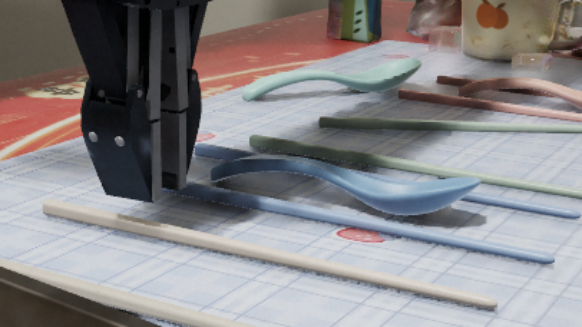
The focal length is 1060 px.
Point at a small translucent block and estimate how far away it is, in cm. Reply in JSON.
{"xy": [532, 65], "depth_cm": 93.8}
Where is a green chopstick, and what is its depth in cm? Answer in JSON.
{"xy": [255, 141], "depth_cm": 66.1}
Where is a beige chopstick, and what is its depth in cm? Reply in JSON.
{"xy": [88, 287], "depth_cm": 42.2}
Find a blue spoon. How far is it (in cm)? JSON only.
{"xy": [417, 195], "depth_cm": 51.7}
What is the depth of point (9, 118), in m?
0.723
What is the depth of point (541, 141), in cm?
70.2
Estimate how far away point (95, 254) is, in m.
0.478
